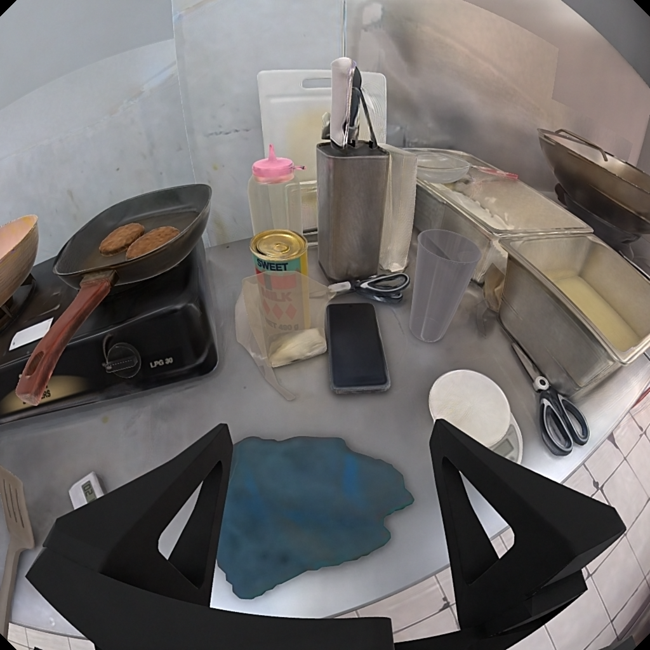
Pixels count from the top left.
> Roughly how far is the steel tray seen at (x=602, y=327) from the blue cloth seen at (x=320, y=518) in the actual scene (inches)?
About 21.4 inches.
> Going by depth from the camera, is the spot at pixel (x=337, y=282) the nearer one relative to the clear plastic cup seen at (x=440, y=297)? Return a boolean.
False
> Is the dark frying pan seen at (x=85, y=268) more than 7 inches from where the picture was taken? Return a boolean.
True
